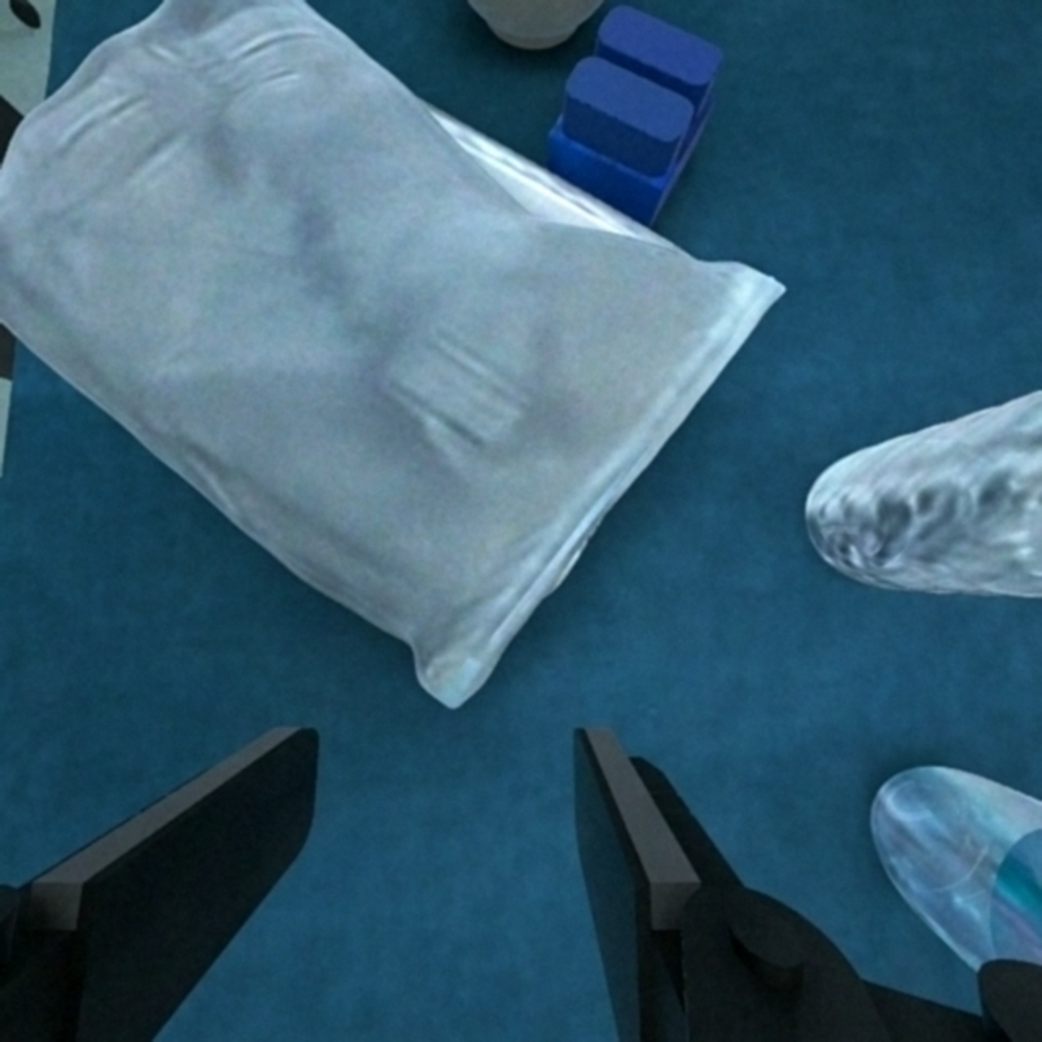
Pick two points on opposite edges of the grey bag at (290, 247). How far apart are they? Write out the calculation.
Real size ≈ 24.4 cm
Edge pixels: (70, 78), (618, 498)
Size in the image = √((618 - 70)² + (498 - 78)²) = 690 px
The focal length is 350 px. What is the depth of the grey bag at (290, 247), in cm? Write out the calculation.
Depth = focal length × real size / size in the image = 350 × 24.4 / 690 = 12.4 cm
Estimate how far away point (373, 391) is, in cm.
11.7
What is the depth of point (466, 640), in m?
0.12
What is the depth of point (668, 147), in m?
0.15
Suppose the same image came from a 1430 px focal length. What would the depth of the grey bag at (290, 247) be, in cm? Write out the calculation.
Depth = focal length × real size / size in the image = 1430 × 24.4 / 690 = 50.6 cm
